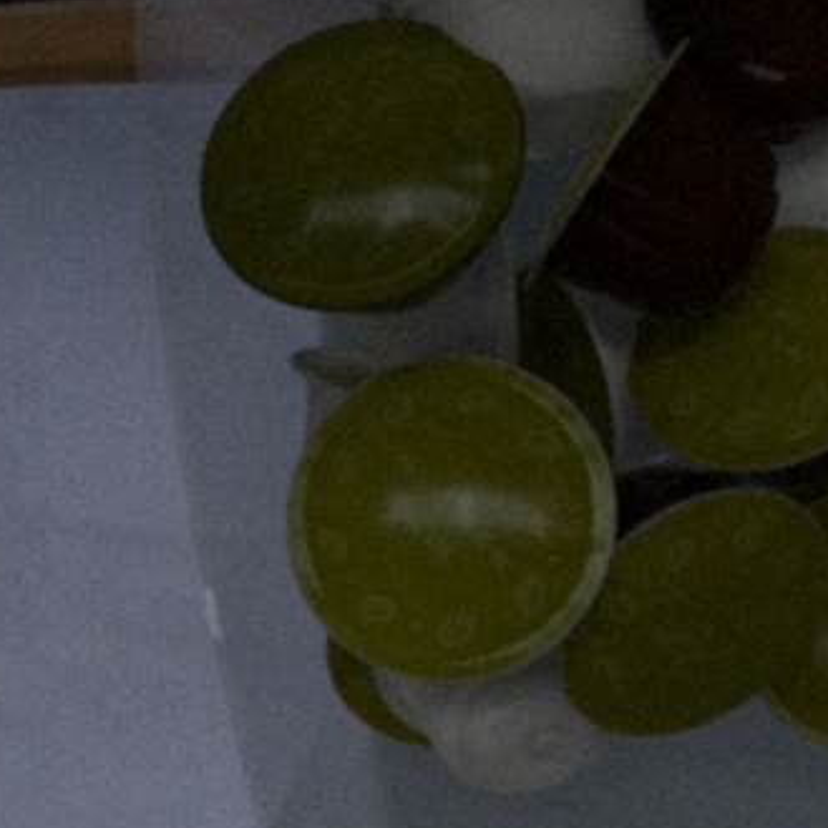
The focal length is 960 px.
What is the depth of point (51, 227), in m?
0.23
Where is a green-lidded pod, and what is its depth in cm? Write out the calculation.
Position in the image: (406, 534)
Opposite edges: (286, 519), (616, 519)
Size in the image = 616 − 286 = 330 px
Real size ≈ 5.6 cm
Distance = focal length × real size ÷ size in the image = 960 × 5.6 ÷ 330 = 16.3 cm
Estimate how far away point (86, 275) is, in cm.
23.7
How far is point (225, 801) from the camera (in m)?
0.25
